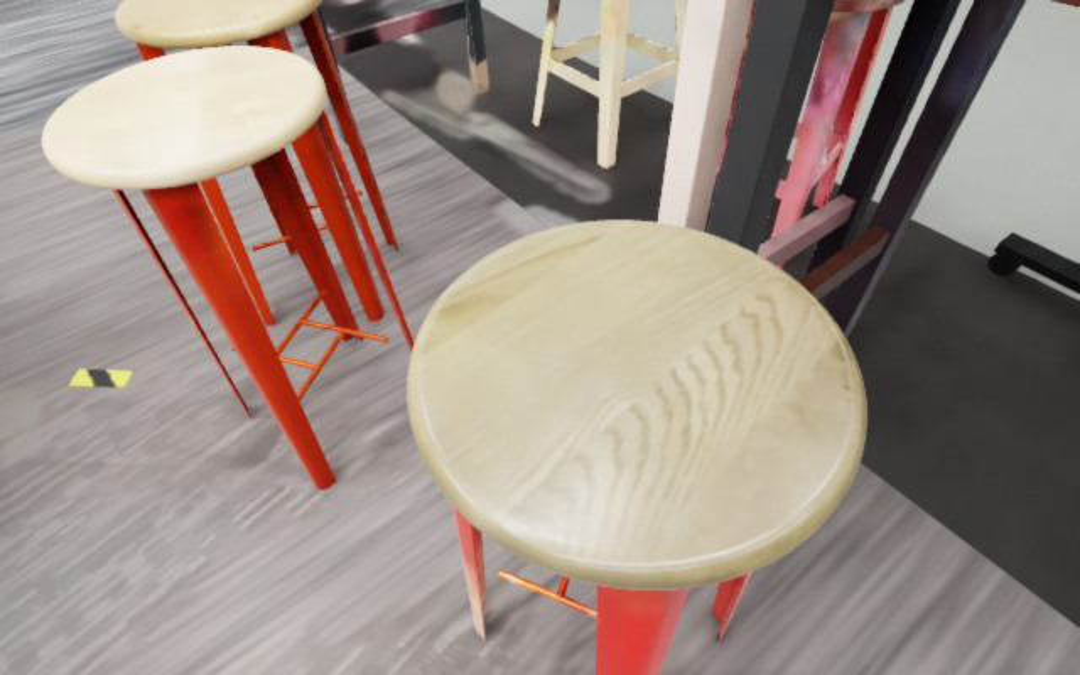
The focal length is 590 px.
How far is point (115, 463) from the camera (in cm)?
118.6
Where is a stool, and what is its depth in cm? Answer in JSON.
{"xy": [613, 78], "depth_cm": 166.0}
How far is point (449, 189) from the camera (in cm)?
178.1
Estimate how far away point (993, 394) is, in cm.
121.3
